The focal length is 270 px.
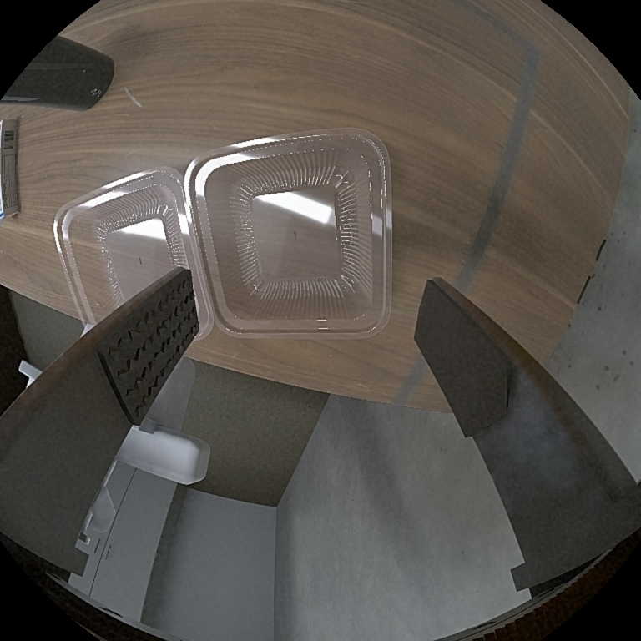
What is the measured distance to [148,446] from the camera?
0.414 metres

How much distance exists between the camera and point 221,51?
0.138 metres

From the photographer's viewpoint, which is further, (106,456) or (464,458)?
(464,458)

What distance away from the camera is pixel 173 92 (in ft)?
0.504

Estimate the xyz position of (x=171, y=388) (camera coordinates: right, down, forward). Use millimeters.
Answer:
(-333, 152, 522)

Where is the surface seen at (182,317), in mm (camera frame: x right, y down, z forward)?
(-46, -1, 81)

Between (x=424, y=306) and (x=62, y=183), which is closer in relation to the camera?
(x=424, y=306)

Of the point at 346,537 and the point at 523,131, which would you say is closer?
the point at 523,131

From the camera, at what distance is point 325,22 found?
12.9 centimetres

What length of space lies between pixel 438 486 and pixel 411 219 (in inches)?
21.30

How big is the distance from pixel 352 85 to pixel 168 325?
230mm

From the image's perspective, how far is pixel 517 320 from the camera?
0.272m

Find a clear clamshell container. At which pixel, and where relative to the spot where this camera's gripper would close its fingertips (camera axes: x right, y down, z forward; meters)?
(165,213), offset (-0.140, -0.094, 0.115)

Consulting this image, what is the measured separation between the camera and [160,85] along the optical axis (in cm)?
14.8

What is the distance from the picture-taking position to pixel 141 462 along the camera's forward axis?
39.4 centimetres

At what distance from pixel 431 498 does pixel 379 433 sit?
34.1 centimetres

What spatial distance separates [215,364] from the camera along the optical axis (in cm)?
29.1

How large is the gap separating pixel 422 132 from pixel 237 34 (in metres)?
0.192
